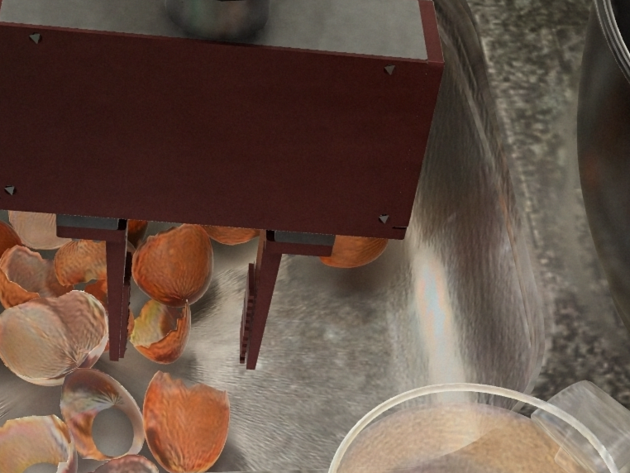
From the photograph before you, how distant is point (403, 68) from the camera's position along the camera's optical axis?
0.513m

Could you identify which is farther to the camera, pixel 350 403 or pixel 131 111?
pixel 350 403

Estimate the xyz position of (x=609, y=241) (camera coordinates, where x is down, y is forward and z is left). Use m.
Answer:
(0.002, 0.534, -0.108)

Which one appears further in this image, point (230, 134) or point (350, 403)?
point (350, 403)

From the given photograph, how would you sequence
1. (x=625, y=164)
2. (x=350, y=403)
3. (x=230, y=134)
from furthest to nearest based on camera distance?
(x=350, y=403) → (x=230, y=134) → (x=625, y=164)

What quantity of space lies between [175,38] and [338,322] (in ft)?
1.026

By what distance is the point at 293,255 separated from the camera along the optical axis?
1.882 ft

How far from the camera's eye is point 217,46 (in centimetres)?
50.4

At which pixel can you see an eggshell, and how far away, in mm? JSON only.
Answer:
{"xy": [101, 393], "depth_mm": 739}

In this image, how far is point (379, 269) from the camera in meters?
0.811

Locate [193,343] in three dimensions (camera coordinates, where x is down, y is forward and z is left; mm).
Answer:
(57, 772, 65)

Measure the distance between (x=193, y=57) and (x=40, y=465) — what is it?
0.946 ft

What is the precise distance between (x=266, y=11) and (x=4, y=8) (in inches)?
3.56

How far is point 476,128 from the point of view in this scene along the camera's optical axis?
71.8cm

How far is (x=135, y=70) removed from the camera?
0.510m

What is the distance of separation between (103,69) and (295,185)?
0.086 meters

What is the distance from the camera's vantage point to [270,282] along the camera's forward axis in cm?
59.2

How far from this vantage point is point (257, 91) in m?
0.517
